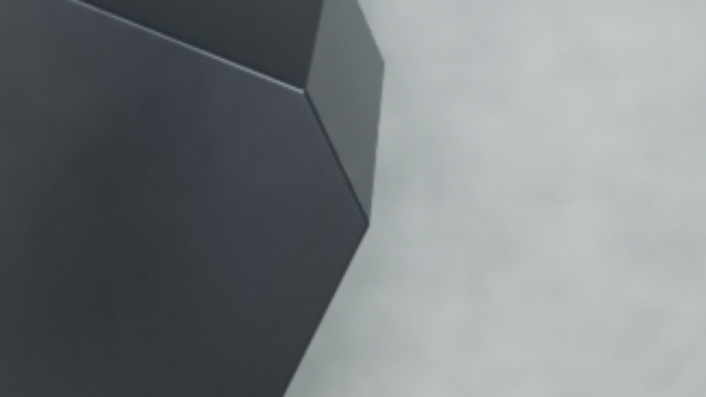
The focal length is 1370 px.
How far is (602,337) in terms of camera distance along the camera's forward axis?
1.072m

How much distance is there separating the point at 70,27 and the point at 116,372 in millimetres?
214

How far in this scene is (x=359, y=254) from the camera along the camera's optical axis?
1046 millimetres

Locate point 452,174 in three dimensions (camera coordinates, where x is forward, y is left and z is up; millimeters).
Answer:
(1005, -74, 18)

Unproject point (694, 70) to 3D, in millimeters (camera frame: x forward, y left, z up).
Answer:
(951, -240, 91)

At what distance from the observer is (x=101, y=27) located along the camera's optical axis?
69.2cm

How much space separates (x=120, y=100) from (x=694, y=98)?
0.439 meters

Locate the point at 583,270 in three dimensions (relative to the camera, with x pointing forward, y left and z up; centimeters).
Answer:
(104.1, -17.7, -5.5)

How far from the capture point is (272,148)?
72.1cm

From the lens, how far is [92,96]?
2.335 feet

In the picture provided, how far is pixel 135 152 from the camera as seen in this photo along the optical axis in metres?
0.727

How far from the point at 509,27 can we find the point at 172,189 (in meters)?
0.311

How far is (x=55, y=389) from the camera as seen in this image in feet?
2.657

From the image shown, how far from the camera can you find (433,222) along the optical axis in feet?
3.370

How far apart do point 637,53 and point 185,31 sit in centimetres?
37.4

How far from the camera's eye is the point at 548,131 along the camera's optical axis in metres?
0.982
